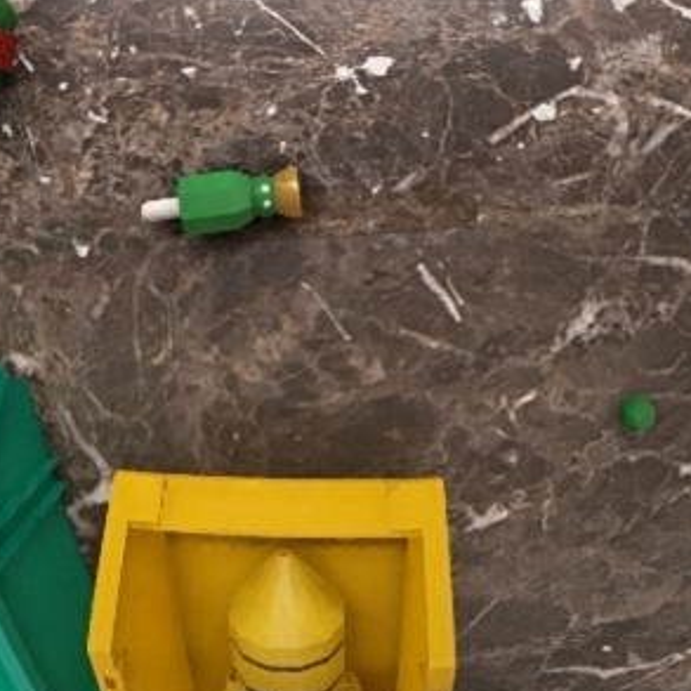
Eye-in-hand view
### So is the yellow container at 298,630 further from the camera than 10 inches, would you say?
Options: Yes | No
No

### From the camera, how far is pixel 371,487?
Options: 46.8 inches | 14.6 inches | 26.1 inches | 8.2 inches
8.2 inches

### What is the direct line distance between the yellow container at 298,630 and pixel 456,378?
Options: 2.1 inches | 4.5 inches
4.5 inches

### If you measured straight from pixel 350,541 to pixel 29,527 with a ruler, what would you get?
Options: 2.6 inches | 1.3 inches | 5.1 inches
5.1 inches

### What's the range from the camera to pixel 494,109?
Options: 7.8 inches | 11.7 inches
7.8 inches

### What's the distance to pixel 456,378 from the camera position?
Options: 6.1 inches | 2.9 inches | 4.2 inches | 8.9 inches
8.9 inches

### pixel 220,93 vs pixel 350,541, which is further away
Options: pixel 220,93 | pixel 350,541
pixel 350,541

### how about pixel 425,225, is it farther than 10 inches from the camera
Options: No | Yes
No

